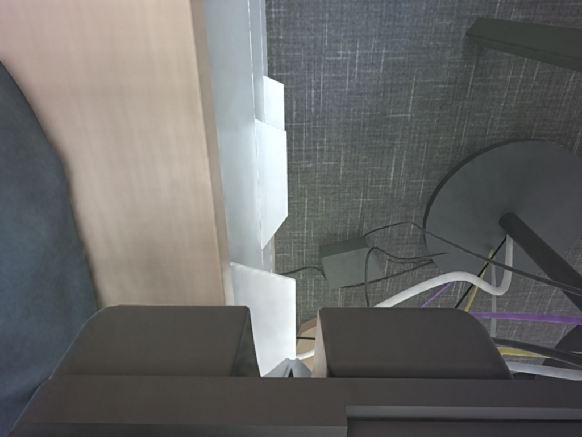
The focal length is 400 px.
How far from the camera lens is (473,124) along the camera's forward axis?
0.79 m

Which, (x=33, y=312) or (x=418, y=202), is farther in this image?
(x=418, y=202)

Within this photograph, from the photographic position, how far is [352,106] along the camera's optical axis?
2.496 ft

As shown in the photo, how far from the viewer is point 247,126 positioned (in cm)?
23.6

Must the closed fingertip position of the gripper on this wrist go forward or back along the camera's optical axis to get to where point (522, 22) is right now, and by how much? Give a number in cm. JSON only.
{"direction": "forward", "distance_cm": 41.3}

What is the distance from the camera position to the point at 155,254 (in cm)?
11.0

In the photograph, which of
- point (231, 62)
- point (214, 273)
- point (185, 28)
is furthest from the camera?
point (231, 62)

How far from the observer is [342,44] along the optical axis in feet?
2.32

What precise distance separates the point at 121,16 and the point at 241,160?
0.377ft

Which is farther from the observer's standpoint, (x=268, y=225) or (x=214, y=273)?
(x=268, y=225)

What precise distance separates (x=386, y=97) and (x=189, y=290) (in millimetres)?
716

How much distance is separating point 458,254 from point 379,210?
215mm

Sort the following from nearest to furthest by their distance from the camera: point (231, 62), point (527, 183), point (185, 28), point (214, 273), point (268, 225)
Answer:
point (185, 28)
point (214, 273)
point (231, 62)
point (268, 225)
point (527, 183)

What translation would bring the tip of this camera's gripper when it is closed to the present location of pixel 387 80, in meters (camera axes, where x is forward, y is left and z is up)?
(0.584, -0.179, 0.313)

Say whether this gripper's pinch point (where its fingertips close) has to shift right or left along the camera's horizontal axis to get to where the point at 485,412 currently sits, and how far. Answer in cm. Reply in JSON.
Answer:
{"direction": "right", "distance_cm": 1.8}

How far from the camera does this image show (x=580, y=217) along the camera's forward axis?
2.863 ft

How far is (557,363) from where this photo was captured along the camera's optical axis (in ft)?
1.58

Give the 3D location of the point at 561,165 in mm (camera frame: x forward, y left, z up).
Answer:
(811, -548, 108)

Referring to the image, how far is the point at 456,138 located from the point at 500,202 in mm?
178

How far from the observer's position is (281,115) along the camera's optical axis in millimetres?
502

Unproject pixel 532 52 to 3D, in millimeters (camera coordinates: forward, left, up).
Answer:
(529, -320, 219)

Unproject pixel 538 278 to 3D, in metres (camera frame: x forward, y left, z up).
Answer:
(0.265, -0.164, -0.040)

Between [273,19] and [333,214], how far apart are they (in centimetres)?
40.1

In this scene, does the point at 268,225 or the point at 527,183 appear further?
the point at 527,183

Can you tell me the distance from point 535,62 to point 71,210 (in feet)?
2.80

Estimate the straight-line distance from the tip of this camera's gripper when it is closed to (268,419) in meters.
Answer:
0.13

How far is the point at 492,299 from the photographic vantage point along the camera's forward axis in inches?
26.35
